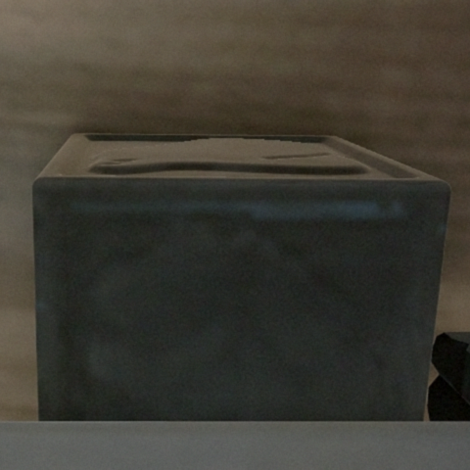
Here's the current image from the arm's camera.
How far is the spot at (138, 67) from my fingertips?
6.1cm

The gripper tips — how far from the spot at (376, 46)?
7.4cm

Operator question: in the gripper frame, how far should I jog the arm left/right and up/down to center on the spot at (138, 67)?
left by 1.0cm, up by 5.0cm

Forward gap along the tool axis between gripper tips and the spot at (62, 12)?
3.4cm

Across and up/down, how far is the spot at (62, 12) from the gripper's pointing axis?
left by 2.5cm, up by 6.0cm

